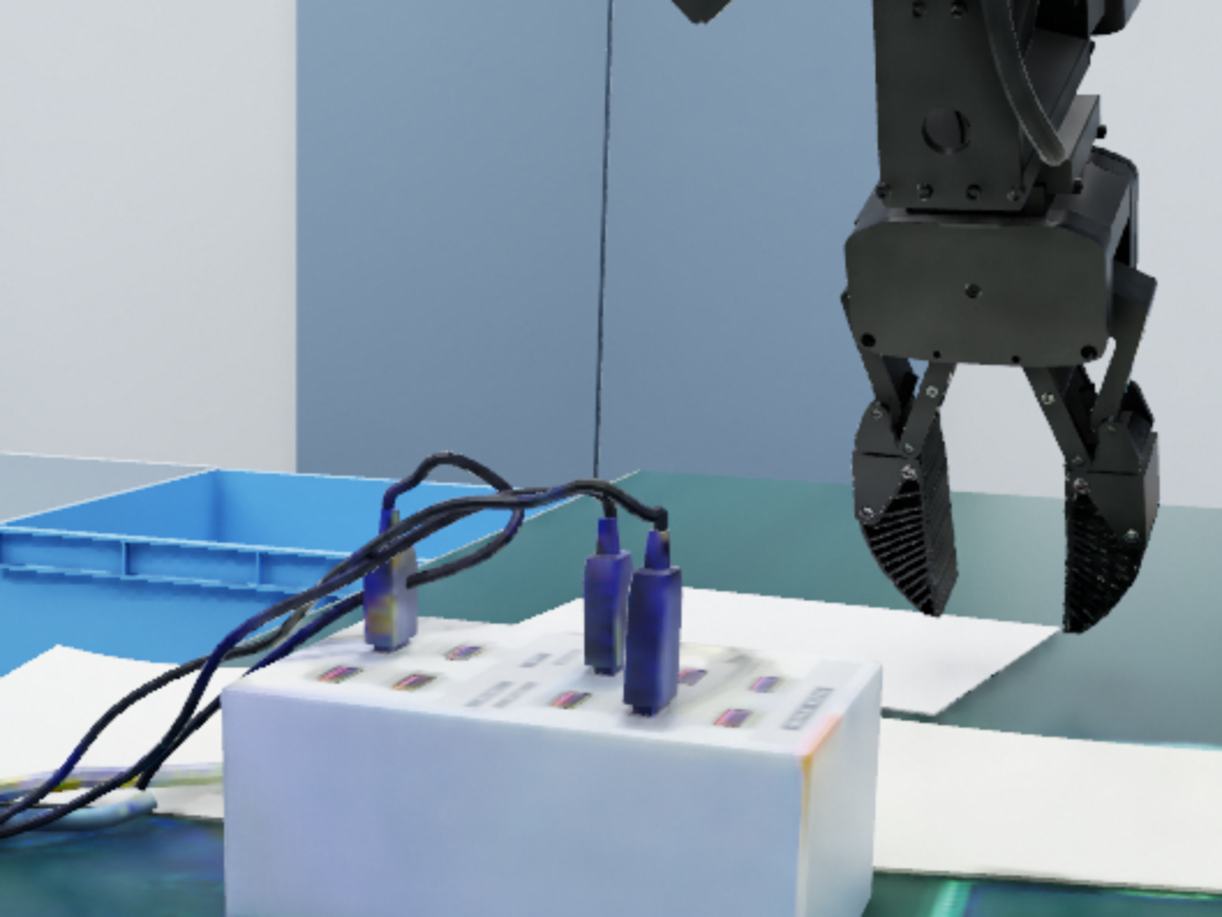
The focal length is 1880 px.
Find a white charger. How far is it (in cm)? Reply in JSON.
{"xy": [721, 809], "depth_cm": 35.8}
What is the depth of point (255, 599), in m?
1.48
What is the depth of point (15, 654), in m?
1.55
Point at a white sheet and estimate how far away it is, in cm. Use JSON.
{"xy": [1195, 795], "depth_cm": 51.8}
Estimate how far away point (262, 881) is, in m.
0.40
